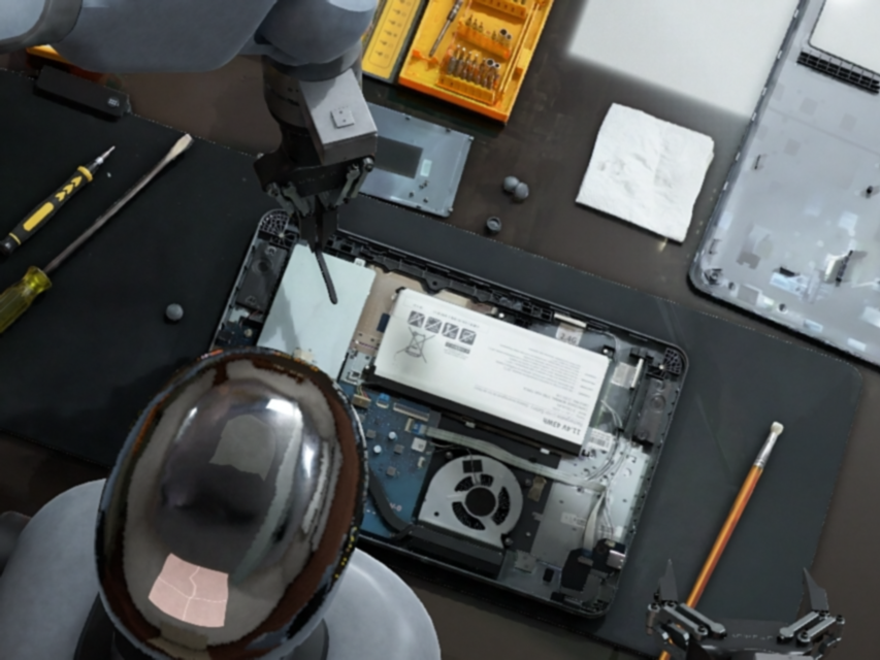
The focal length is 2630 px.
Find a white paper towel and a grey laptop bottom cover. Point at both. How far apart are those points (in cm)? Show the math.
White paper towel: at (638, 173), depth ≈ 227.9 cm
Grey laptop bottom cover: at (839, 193), depth ≈ 230.3 cm
Gap in the image plane ≈ 17.8 cm
Depth gap = 230.3 − 227.9 = 2.4 cm
Distance = √(gap in the image plane² + depth gap²) = √(17.8² + 2.4²) = 18.0 cm
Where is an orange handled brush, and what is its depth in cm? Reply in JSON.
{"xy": [761, 462], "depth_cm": 218.7}
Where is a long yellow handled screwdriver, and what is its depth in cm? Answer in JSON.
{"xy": [23, 294], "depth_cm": 214.2}
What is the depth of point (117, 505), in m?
1.311
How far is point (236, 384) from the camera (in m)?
1.319
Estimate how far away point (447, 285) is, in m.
2.205
